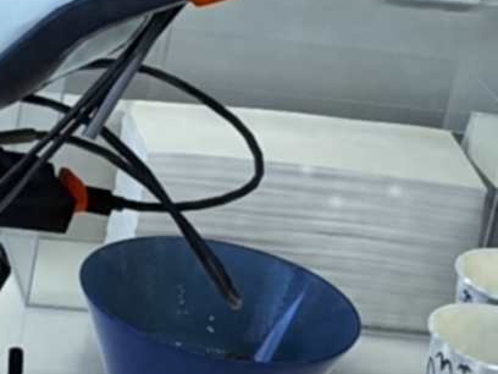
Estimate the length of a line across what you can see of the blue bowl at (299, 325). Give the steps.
Physical span ≈ 14.9 cm
Edge pixels: (89, 313), (336, 363)
Apparent span = sqrt((336 - 89)^2 + (363 - 313)^2) = 252 px
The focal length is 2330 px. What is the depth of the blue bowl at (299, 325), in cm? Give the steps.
Depth = focal length * physical span / apparent span = 2330 * 14.9 / 252 = 137.8 cm
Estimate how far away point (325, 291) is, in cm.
147.2
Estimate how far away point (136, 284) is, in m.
1.487
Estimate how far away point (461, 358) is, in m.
1.295
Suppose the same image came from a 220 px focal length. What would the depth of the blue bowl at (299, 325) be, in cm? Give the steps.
Depth = focal length * physical span / apparent span = 220 * 14.9 / 252 = 13.0 cm
